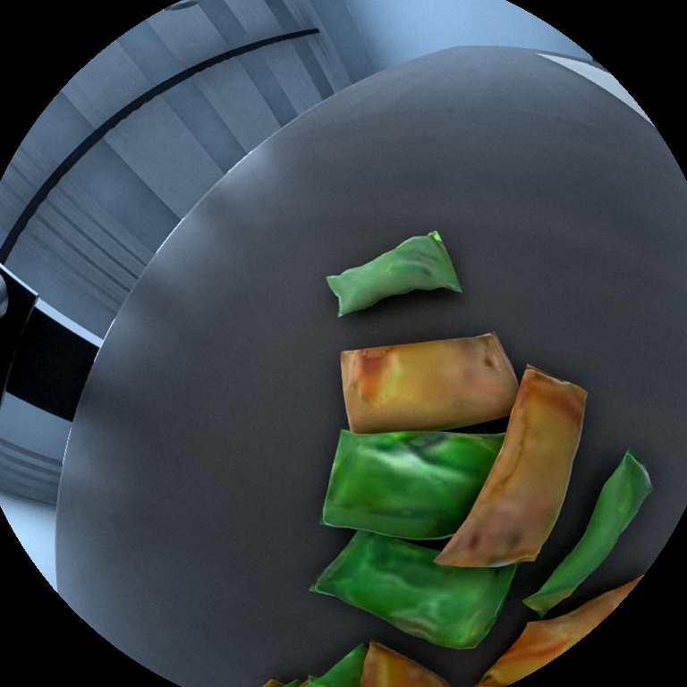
Let me know the depth of the point at (74, 437). [inches]
6.7 inches
Find the distance between the green candy located at (393, 568) and the camera. [inches]
1.7 inches
does the camera sit more than 3.2 inches from the orange candy located at (535, 455)
no
How far is the point at (485, 178) from where the picture was taken (inches)?
4.1 inches
What's the distance from my viewpoint to the point at (485, 213) (inches)?
3.7 inches
depth check: the point at (402, 529) vs the point at (406, 154), which is farther
the point at (406, 154)
